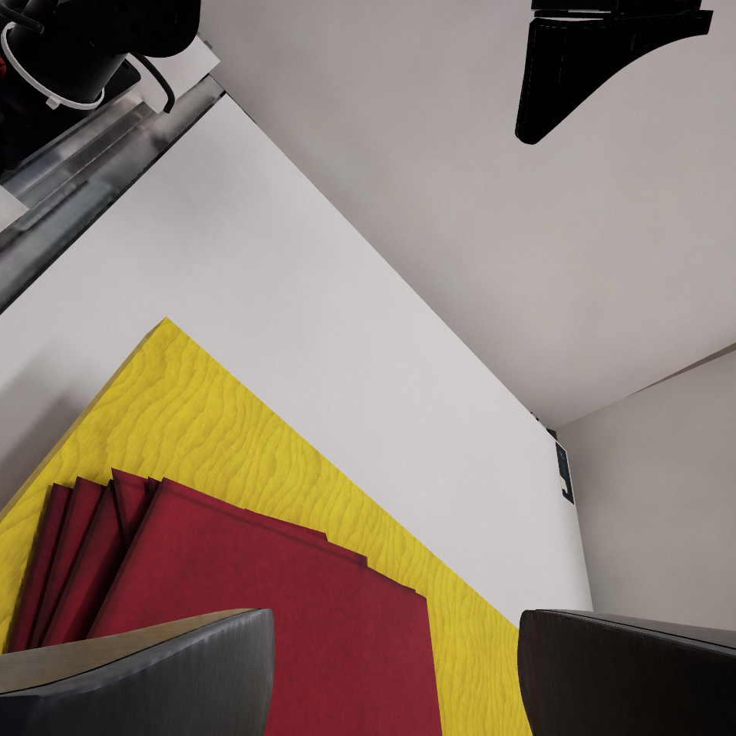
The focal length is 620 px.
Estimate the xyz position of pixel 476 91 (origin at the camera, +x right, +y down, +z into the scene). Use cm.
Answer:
(12.6, -31.9, 71.7)

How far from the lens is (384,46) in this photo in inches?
27.48

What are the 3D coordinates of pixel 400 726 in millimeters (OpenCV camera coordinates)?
(15, 165, 283)

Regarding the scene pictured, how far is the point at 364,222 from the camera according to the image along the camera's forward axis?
2.731 feet

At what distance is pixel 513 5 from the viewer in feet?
2.168

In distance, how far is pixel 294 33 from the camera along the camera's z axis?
2.296 ft

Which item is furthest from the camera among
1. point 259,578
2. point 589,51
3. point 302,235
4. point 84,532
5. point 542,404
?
point 542,404

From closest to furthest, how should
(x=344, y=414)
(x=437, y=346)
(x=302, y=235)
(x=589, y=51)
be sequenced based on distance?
(x=589, y=51)
(x=344, y=414)
(x=302, y=235)
(x=437, y=346)

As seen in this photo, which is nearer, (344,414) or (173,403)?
(173,403)

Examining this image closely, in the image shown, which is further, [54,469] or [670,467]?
[670,467]

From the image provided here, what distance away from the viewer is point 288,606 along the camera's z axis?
0.262 metres

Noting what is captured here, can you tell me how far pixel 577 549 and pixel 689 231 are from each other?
0.437 metres

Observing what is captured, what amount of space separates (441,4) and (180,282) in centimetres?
43.5

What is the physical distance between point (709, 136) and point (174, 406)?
707 millimetres

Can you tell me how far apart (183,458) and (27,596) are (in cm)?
9.4

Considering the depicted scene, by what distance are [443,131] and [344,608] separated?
24.31 inches

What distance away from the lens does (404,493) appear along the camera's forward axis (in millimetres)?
574

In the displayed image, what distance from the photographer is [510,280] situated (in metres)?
0.862

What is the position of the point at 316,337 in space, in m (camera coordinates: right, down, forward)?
(-0.049, -0.029, 0.588)

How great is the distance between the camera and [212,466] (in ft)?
0.993

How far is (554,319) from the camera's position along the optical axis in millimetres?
894

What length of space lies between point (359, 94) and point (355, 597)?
0.615 metres

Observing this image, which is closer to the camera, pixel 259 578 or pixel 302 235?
pixel 259 578
